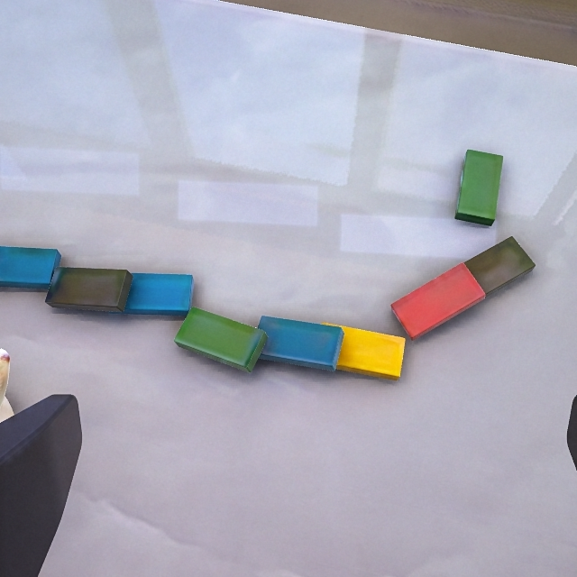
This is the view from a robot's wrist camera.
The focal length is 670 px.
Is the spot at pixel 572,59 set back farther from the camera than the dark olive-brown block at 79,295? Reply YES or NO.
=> YES
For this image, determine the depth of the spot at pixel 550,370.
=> approx. 34.5 centimeters
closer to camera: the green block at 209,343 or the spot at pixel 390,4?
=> the green block at 209,343
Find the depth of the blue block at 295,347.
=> approx. 33.6 centimeters
